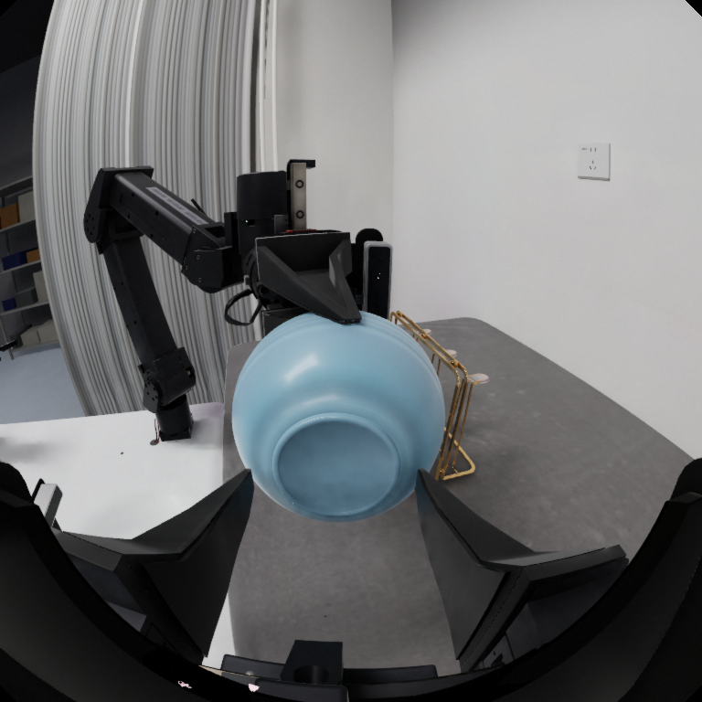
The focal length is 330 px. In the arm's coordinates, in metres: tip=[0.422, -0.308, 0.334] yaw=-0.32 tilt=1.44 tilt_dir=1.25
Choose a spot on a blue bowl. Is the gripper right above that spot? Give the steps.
Blue bowl: at (339, 439)
Spot straight below the gripper: (344, 643)
Offset right in the picture ≈ 0.002 m
Offset up in the picture ≈ 0.011 m
Picture right, in the arm's axes = (cos(yaw), sin(yaw)) = (cos(-0.32), sin(-0.32)) = (0.949, -0.315)
Picture up, in the arm's axes = (-sin(yaw), cos(yaw)) = (0.315, 0.949)
Move = offset right · picture right + offset up · picture up = 0.002 · (0.949, -0.315) + 0.011 · (0.315, 0.949) = (0.005, 0.010) m
Goal = tip + move = (0.422, -0.308) + (0.005, 0.010) = (0.427, -0.298) m
Length of the move = √(0.005² + 0.010²) = 0.011 m
Lined up (within 0.02 m)? 0.011 < 0.02, so yes
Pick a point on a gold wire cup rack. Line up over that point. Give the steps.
Gold wire cup rack: at (453, 364)
Spot straight below the gripper: (344, 643)
Offset right in the picture ≈ 0.123 m
Offset up in the picture ≈ 0.239 m
Picture right, in the arm's axes = (cos(yaw), sin(yaw)) = (cos(-0.32), sin(-0.32)) = (0.949, -0.315)
Picture up, in the arm's axes = (-sin(yaw), cos(yaw)) = (0.315, 0.949)
Move = offset right · picture right + offset up · picture up = 0.123 · (0.949, -0.315) + 0.239 · (0.315, 0.949) = (0.192, 0.188) m
Goal = tip + move = (0.422, -0.308) + (0.192, 0.188) = (0.614, -0.120) m
Length of the move = √(0.192² + 0.188²) = 0.269 m
Lined up already (within 0.02 m)? 0.269 ≥ 0.02, so no
